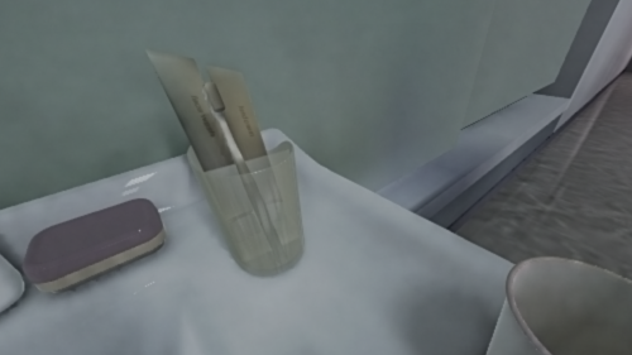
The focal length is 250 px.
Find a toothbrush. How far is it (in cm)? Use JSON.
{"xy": [243, 168], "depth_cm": 22.9}
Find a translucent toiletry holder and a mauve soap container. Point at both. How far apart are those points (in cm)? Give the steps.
Translucent toiletry holder: pixel (268, 240), depth ≈ 22.2 cm
Mauve soap container: pixel (134, 221), depth ≈ 24.8 cm
Difference in the image plane ≈ 14.1 cm
Depth difference = 24.8 − 22.2 = 2.6 cm
Distance = √(difference in the image plane² + depth difference²) = √(14.1² + 2.6²) = 14.3 cm
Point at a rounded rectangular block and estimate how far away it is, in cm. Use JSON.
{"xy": [105, 267], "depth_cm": 22.8}
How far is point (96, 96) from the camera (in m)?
0.33
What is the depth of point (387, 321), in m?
0.20
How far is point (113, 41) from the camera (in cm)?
31.9
